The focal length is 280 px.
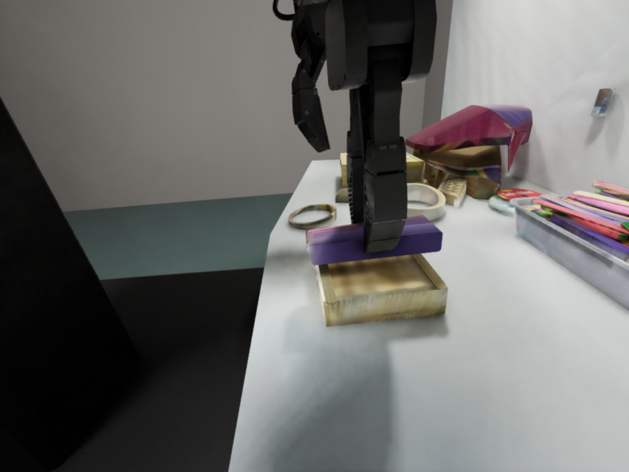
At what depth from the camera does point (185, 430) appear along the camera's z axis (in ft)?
0.992

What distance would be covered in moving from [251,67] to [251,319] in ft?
5.811

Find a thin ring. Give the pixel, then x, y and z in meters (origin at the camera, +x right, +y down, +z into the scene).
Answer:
[318,224], at (0.006, -0.018, 0.426)

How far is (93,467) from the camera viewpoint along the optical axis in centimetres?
27.9

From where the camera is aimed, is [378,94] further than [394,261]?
No

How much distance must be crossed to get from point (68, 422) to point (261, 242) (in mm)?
1124

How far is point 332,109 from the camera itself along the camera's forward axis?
5.996 feet

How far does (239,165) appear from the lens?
2.010 m

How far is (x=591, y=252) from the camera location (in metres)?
0.255

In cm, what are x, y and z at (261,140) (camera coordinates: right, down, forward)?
(-36.9, -66.4, 192.7)

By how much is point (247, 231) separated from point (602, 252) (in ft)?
4.724

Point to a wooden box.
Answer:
(381,289)

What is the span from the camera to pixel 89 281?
33.1cm

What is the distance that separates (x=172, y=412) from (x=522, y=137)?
24.83 inches

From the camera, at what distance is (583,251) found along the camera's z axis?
0.264m

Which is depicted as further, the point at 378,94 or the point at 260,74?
the point at 260,74

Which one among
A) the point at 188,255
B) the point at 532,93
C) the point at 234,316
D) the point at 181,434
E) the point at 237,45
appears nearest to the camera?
the point at 181,434

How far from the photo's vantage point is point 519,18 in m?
0.523

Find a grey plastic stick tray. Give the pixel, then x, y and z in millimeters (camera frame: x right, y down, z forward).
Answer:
[597,272], at (258, 33, 252)

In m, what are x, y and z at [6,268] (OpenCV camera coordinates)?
(-0.274, 0.029, 0.247)
